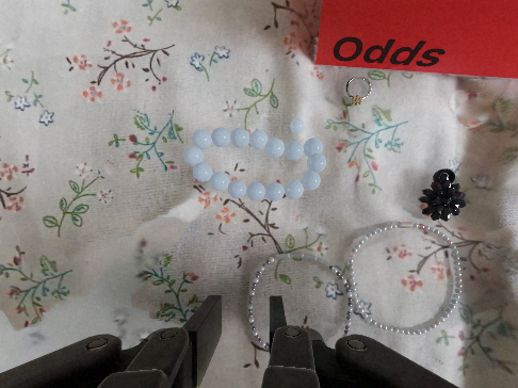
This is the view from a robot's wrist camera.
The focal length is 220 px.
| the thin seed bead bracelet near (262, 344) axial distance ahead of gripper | 0.009 meters |
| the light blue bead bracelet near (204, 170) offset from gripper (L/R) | left 0.024 meters |
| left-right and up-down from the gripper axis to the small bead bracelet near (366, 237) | right 0.067 meters, then up 0.040 meters |
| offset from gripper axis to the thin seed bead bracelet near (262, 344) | right 0.008 meters, then down 0.021 meters |
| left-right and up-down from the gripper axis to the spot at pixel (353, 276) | right 0.059 meters, then up 0.018 meters |
